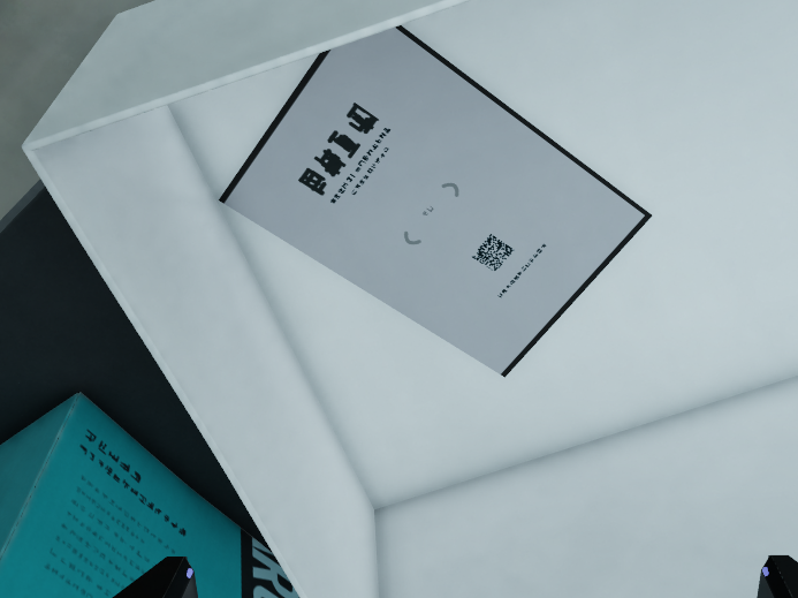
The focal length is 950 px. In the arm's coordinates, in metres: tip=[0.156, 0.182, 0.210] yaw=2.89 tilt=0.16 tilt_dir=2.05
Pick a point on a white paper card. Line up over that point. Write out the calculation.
White paper card: at (397, 158)
Going straight down, the gripper lands at: (395, 40)
Offset right in the image ≈ -0.001 m
Offset up in the image ≈ -0.052 m
Image right, in the arm's axes = (cos(yaw), sin(yaw)) = (cos(2.89), sin(2.89)) = (-0.969, 0.249)
Image up, in the arm's axes = (-sin(yaw), cos(yaw)) = (-0.249, -0.969)
Move = offset right × image right + offset up × image up = -0.001 × (-0.969, 0.249) + (-0.052) × (-0.249, -0.969) = (0.014, 0.050) m
Target = tip + move = (0.156, 0.182) + (0.014, 0.050) = (0.170, 0.232) m
Length of the move = √(0.014² + 0.050²) = 0.052 m
Already lined up (within 0.02 m)? 0.052 ≥ 0.02, so no
